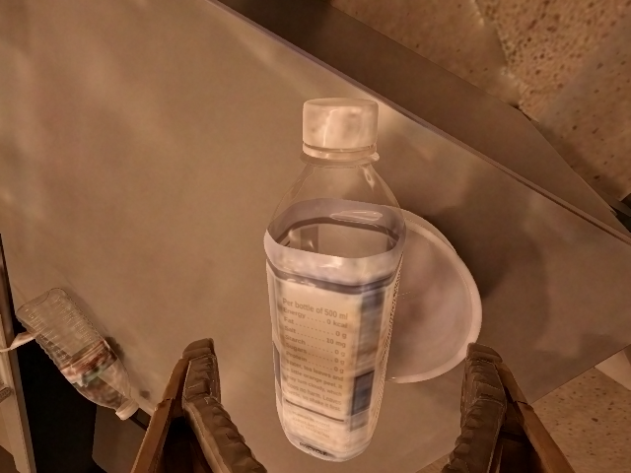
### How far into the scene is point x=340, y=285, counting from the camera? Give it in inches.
Estimated at 5.5 in.

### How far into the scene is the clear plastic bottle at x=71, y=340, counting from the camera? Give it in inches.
Estimated at 18.3 in.

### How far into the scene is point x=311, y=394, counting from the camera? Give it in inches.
Estimated at 7.0 in.

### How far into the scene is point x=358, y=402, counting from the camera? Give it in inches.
Estimated at 6.8 in.

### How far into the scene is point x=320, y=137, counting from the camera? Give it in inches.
Estimated at 5.1 in.

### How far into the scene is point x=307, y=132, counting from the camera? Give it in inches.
Estimated at 5.3 in.

